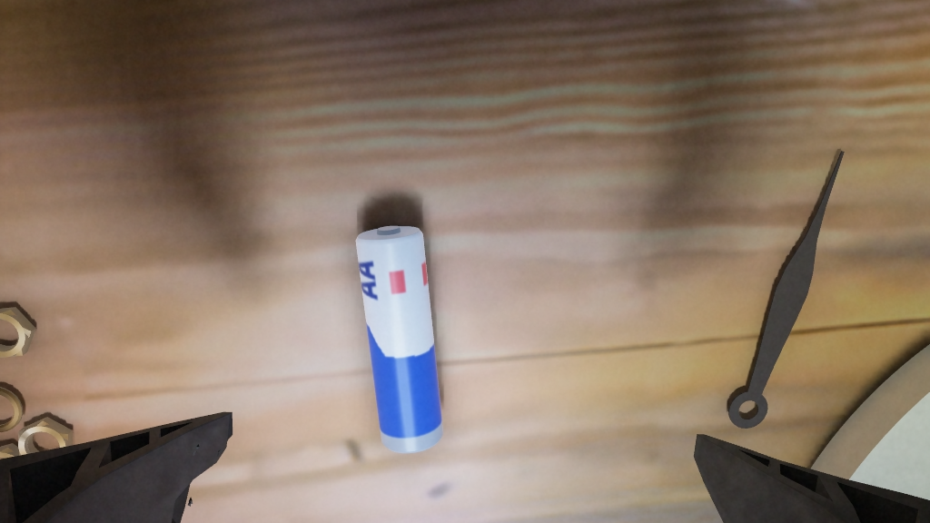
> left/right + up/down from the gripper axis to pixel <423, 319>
left: 0.9 cm, then up: 1.3 cm
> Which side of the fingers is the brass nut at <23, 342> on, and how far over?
left: 9.6 cm
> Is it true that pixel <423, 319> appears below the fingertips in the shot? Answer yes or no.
no
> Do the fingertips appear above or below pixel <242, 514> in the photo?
above
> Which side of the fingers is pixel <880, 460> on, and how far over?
right: 10.1 cm
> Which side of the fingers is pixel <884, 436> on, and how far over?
right: 10.1 cm
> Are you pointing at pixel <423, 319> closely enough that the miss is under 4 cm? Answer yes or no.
yes
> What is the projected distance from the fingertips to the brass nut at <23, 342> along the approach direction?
2.7 cm
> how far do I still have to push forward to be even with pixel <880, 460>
3.9 cm
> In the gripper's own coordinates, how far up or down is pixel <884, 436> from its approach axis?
down: 2.0 cm
